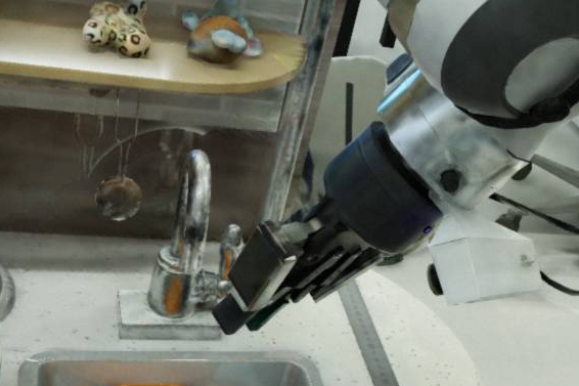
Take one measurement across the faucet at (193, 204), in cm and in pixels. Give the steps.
Physical size ~ 9.5 cm
Edges: (183, 273), (202, 150)
Size in the image = sqrt((202 - 183)**2 + (273 - 150)**2) = 124 px
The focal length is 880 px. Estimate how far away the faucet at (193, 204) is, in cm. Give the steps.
Depth = focal length * physical size / size in the image = 880 * 9.5 / 124 = 67.4 cm
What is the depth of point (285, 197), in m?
0.884
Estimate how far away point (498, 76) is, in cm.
39.7
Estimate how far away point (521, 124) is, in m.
0.432
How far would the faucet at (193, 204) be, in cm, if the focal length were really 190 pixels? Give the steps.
Depth = focal length * physical size / size in the image = 190 * 9.5 / 124 = 14.6 cm
